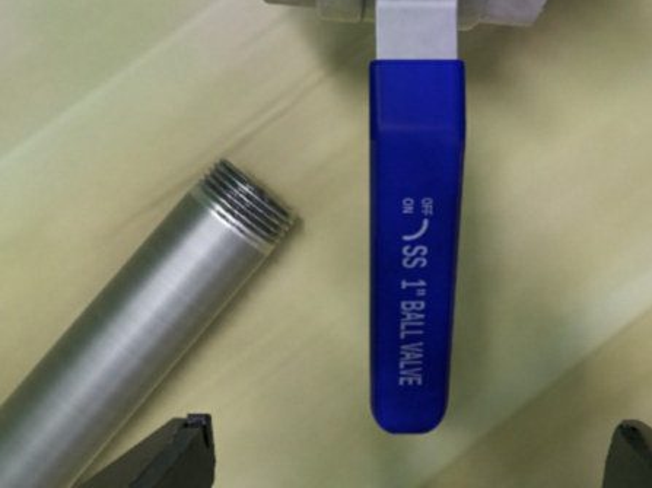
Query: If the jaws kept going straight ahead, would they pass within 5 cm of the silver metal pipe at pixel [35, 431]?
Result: No
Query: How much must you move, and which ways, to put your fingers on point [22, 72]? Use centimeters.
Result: 13.5 cm to the left / 1.0 cm up / 16.8 cm forward
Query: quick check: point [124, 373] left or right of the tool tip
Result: Left
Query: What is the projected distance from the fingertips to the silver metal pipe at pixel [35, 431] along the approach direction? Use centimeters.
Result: Roughly 7.5 cm
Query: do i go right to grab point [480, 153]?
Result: Yes
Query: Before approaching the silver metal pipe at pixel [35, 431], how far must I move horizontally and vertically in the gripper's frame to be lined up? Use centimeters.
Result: 10.3 cm to the left / 6.9 cm down
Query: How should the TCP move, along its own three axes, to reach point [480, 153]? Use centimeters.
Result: 2.7 cm to the right / 1.1 cm down / 14.8 cm forward
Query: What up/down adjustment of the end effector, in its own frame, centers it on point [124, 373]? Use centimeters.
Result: 5.7 cm down
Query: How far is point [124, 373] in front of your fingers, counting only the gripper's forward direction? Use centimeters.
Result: Roughly 8.6 cm
